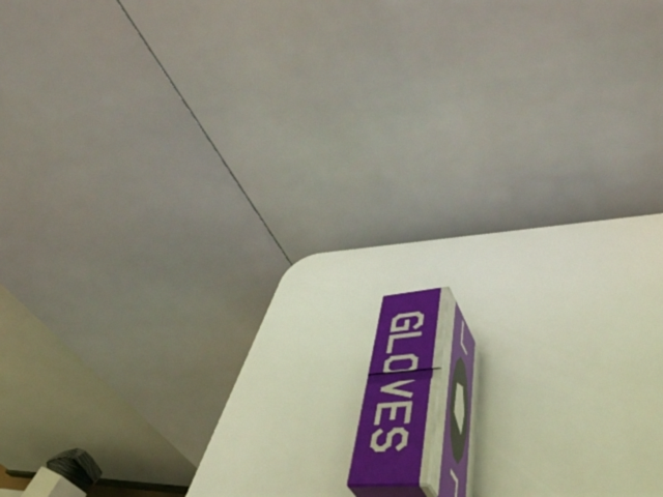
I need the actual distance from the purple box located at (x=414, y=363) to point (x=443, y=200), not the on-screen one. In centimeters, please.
18 cm.
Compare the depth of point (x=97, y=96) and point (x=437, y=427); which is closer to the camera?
Point (x=437, y=427).
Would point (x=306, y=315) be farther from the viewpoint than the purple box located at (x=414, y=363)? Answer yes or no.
Yes.
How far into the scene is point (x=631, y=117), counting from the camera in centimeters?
42 cm.
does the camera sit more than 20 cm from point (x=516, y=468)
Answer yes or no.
Yes.
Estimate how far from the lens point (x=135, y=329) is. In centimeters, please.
79 cm.
